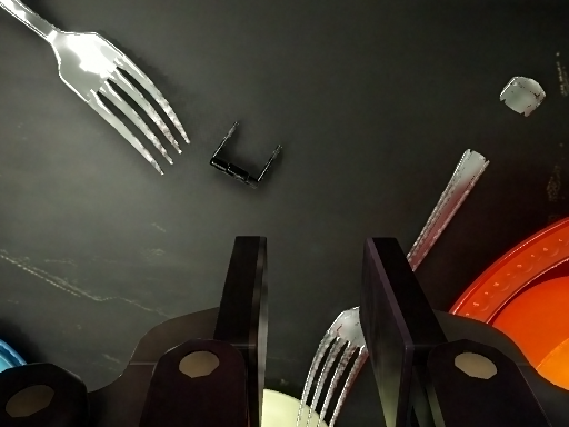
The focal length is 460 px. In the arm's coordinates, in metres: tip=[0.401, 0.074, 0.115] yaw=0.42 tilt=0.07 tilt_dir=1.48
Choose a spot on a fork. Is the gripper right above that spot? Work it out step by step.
Fork: pixel (77, 67)
Where the gripper would land: (291, 169)
Gap right in the image ≈ -0.087 m
Gap up in the image ≈ 0.044 m
Image right, in the arm's axes = (cos(yaw), sin(yaw)) = (cos(0.42), sin(0.42)) = (0.913, 0.408)
Image up, in the arm's axes = (-sin(yaw), cos(yaw)) = (-0.408, 0.913)
Move = gap right × image right + gap up × image up = -0.087 × (0.913, 0.408) + 0.044 × (-0.408, 0.913) = (-0.097, 0.005) m
New position = tip + move = (0.401, 0.074) + (-0.097, 0.005) = (0.304, 0.079) m
Length of the move = √((-0.097)² + 0.005²) = 0.097 m
Lined up (within 0.02 m)? 0.097 ≥ 0.02, so no
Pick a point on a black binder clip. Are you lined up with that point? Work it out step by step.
Black binder clip: pixel (242, 177)
Where the gripper would land: (291, 169)
Gap right in the image ≈ -0.021 m
Gap up in the image ≈ 0.000 m
Image right, in the arm's axes = (cos(yaw), sin(yaw)) = (cos(0.42), sin(0.42)) = (0.913, 0.408)
Image up, in the arm's axes = (-sin(yaw), cos(yaw)) = (-0.408, 0.913)
Move = gap right × image right + gap up × image up = -0.021 × (0.913, 0.408) + 0.000 × (-0.408, 0.913) = (-0.019, -0.009) m
New position = tip + move = (0.401, 0.074) + (-0.019, -0.009) = (0.382, 0.065) m
Length of the move = √((-0.019)² + (-0.009)²) = 0.021 m
Lined up (within 0.02 m)? 0.021 ≥ 0.02, so no
